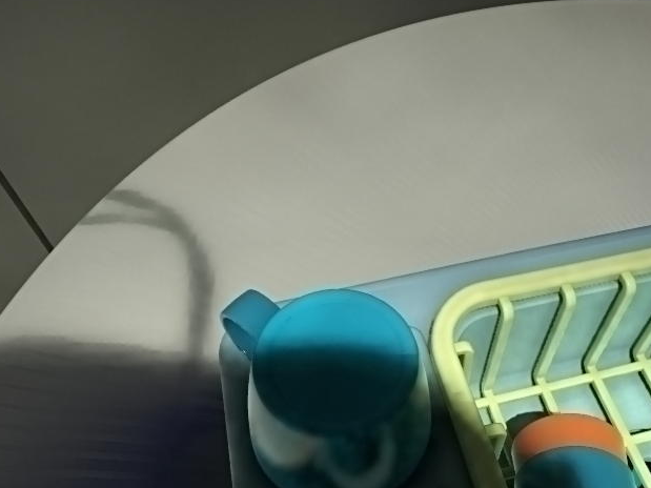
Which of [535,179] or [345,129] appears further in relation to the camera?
[345,129]

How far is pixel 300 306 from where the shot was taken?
0.168m

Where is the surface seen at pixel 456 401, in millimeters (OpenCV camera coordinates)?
(43, 51, 184)

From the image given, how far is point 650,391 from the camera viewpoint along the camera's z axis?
25.2 cm

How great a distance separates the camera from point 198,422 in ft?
0.977

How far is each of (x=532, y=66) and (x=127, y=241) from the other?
333 mm

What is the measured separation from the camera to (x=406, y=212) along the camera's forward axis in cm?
37.7

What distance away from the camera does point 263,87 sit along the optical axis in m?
0.463

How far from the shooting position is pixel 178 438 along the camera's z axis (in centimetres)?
29.3

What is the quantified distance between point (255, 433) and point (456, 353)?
0.239 feet

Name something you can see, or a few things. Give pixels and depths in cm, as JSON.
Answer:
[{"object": "tumbler", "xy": [546, 430], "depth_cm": 20.4}, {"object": "blue toy cup", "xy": [355, 411], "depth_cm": 14.8}]

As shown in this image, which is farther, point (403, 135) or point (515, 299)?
point (403, 135)

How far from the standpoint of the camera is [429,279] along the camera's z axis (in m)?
0.225

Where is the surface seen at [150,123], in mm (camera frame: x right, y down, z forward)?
(-235, -162, 836)

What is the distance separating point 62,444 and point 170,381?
5.7 cm

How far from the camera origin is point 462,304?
207mm

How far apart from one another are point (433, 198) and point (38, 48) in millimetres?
542

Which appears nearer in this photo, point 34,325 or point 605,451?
point 605,451
